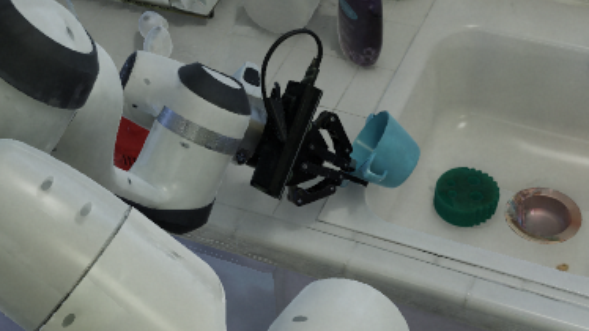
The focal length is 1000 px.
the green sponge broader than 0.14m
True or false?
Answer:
false
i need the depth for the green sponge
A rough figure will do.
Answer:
1.5m
